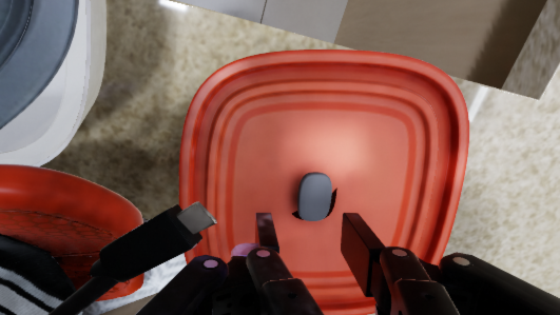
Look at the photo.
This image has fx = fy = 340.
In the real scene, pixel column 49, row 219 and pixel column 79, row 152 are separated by 0.095 meters, point to point.
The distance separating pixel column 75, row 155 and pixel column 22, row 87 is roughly 0.118 meters.
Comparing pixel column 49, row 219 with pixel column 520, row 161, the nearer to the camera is pixel column 49, row 219.
